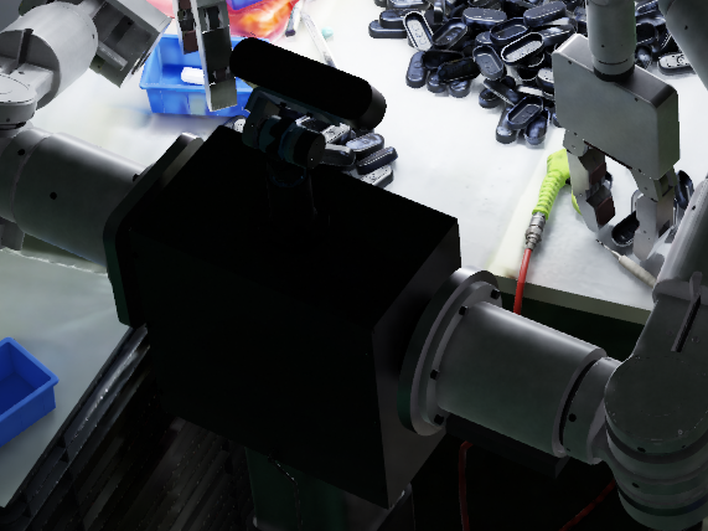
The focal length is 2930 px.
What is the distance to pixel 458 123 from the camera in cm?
365.9

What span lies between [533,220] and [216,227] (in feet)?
2.33

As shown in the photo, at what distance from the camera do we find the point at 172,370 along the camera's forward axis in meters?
3.04

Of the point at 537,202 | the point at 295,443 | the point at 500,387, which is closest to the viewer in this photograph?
the point at 500,387

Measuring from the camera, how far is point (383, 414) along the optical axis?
289.1cm

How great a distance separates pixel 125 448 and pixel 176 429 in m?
0.15

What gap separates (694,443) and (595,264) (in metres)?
0.76

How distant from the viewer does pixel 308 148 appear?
2.77 m

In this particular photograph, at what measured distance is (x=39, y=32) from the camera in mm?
3197

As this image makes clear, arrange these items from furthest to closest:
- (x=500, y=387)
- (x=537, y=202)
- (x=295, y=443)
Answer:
(x=537, y=202) > (x=295, y=443) > (x=500, y=387)

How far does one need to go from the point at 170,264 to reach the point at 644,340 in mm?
481

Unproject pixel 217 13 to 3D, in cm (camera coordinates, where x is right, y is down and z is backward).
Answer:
(-16.0, -29.6, -344.3)

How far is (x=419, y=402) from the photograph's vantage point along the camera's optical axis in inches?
112.09

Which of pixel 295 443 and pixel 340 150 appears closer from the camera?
pixel 295 443

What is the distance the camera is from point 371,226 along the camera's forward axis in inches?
113.40

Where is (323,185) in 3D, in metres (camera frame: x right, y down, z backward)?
(-0.031, -0.080, -2.922)

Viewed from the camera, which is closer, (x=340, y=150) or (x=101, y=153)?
(x=101, y=153)

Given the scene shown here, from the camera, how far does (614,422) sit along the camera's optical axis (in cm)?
272.8

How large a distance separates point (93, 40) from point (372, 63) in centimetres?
52.5

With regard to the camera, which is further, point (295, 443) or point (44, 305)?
point (44, 305)

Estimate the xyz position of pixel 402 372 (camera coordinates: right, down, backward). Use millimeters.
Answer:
(47, 104, -2824)

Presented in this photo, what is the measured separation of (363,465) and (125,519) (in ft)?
2.83

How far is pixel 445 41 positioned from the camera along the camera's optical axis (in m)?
3.72
